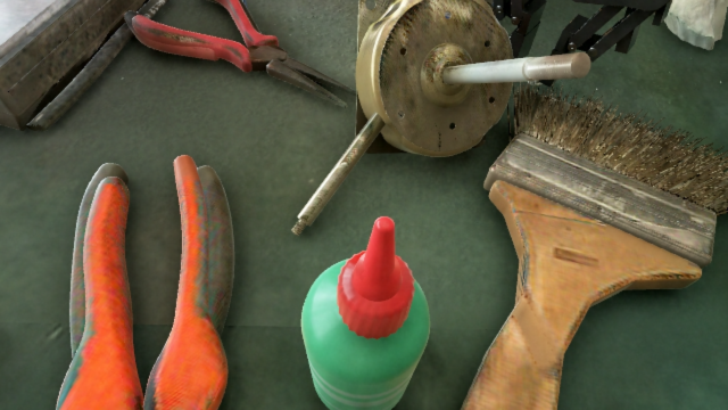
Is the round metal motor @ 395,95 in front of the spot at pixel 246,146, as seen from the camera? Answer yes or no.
yes
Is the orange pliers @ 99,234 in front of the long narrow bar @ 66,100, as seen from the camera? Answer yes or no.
yes
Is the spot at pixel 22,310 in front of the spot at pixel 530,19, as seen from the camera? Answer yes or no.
yes
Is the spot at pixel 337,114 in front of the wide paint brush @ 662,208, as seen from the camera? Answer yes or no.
no
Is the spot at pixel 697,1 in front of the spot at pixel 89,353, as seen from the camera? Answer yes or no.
no
